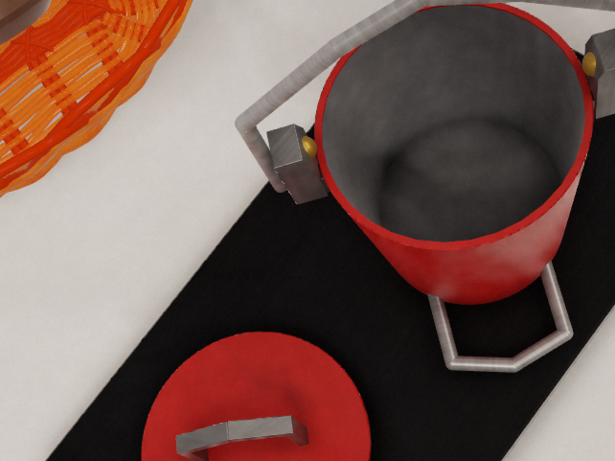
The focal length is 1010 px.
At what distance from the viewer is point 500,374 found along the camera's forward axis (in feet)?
0.911

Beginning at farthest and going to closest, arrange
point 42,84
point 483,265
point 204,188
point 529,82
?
point 42,84 > point 204,188 > point 529,82 > point 483,265

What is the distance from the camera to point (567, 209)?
0.818 feet

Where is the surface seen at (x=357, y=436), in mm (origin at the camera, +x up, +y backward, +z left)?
(-56, -274, -14)

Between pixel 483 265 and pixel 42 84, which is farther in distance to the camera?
pixel 42 84

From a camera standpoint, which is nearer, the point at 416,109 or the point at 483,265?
the point at 483,265

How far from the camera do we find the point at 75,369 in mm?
317

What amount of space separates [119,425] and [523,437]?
0.117 metres

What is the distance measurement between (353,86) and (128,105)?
113 mm

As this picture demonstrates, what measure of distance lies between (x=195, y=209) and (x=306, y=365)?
0.071 m

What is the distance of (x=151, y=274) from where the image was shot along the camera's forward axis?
12.70 inches

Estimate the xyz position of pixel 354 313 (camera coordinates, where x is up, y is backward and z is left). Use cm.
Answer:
(-2.4, -29.4, -1.4)

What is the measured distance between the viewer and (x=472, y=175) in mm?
289

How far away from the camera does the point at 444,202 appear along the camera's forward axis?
28.8cm

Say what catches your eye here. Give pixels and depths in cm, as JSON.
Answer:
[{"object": "red pail", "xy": [486, 113], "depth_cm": 29.1}]

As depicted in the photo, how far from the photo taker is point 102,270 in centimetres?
32.7

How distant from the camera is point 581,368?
11.04 inches

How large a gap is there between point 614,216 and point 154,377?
14.2 centimetres
